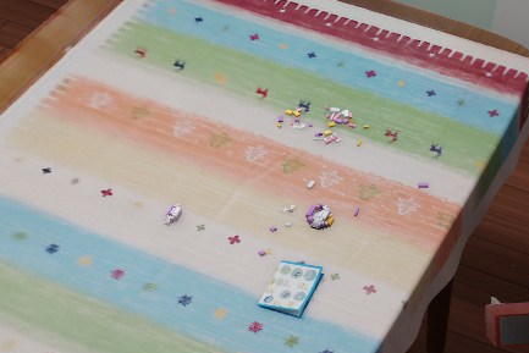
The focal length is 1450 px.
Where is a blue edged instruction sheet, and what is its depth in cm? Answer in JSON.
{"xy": [287, 301], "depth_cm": 216.9}
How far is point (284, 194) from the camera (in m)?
2.344
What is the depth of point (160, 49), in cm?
260.1
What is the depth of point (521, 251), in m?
3.346
